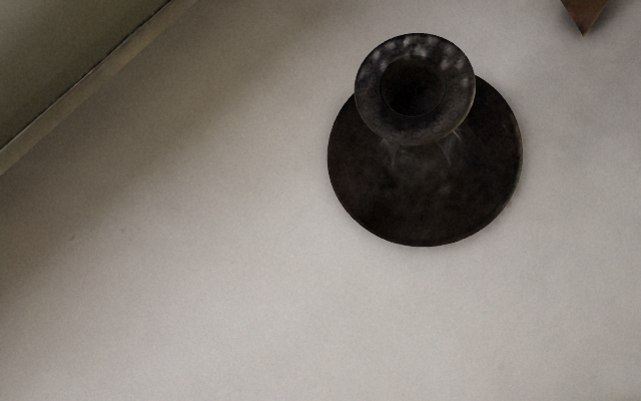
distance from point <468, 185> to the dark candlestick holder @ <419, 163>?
1.3 in.

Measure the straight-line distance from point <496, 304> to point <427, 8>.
6.1 in.

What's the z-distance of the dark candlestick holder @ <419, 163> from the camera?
9.3 in.

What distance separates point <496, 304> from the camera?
10.0 in.

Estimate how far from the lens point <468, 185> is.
10.0 in.

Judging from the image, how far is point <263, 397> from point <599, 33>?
9.6 in.

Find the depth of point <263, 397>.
10.5 in.

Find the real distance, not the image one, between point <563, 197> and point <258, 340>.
6.4 in.

